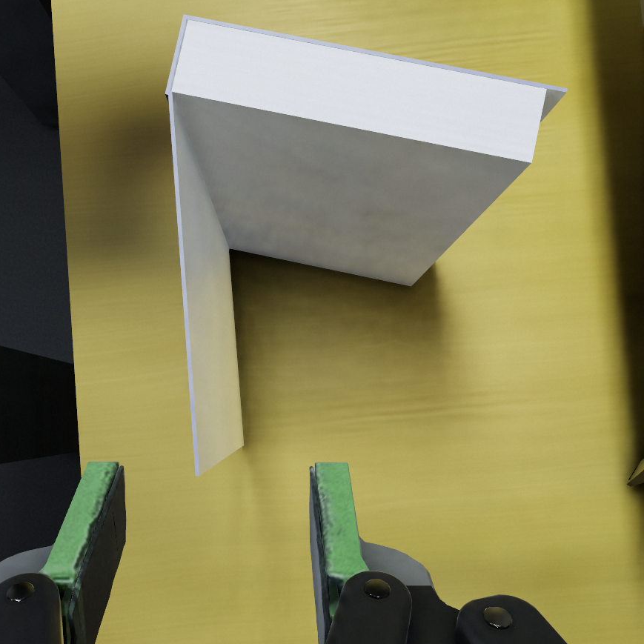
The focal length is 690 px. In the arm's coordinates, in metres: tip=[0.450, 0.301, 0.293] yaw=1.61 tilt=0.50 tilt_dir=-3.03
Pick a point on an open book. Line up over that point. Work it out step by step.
Open book: at (305, 119)
Spot straight below the gripper: (267, 443)
Offset right in the picture: about 0.023 m
Offset up in the picture: about 0.138 m
Picture right, in the arm's axes = (cos(yaw), sin(yaw)) = (cos(1.61), sin(1.61)) = (-0.039, 0.999)
Picture up, in the arm's axes = (-sin(yaw), cos(yaw)) = (-0.999, -0.039)
Move = offset right * picture right + offset up * picture up = 0.023 * (-0.039, 0.999) + 0.138 * (-0.999, -0.039) = (-0.139, 0.018) m
Target = tip + move = (0.450, 0.301) + (-0.139, 0.018) = (0.311, 0.319) m
Distance to move = sqrt((-0.139)^2 + 0.018^2) = 0.140 m
Lined up already (within 0.02 m)? 0.140 >= 0.02, so no
